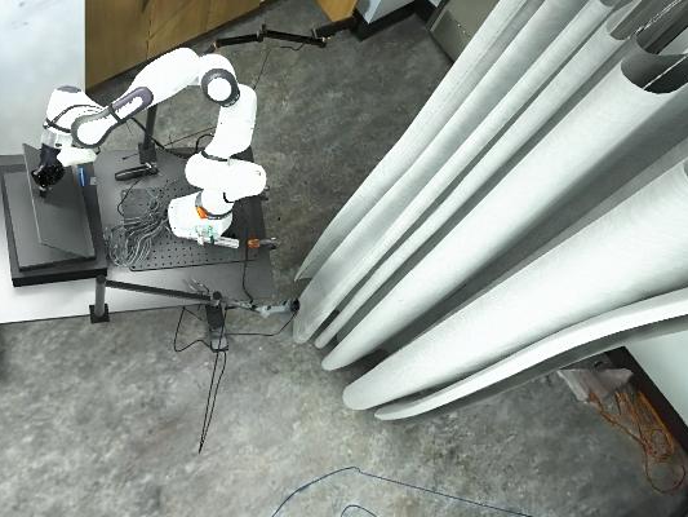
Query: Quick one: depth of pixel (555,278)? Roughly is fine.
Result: 2.0 m
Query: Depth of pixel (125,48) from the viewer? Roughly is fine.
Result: 3.7 m
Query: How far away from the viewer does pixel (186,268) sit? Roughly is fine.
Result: 2.9 m
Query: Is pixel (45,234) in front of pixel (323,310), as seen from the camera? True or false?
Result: true
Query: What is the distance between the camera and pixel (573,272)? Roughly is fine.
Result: 1.9 m
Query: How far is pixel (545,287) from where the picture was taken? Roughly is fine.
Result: 2.1 m
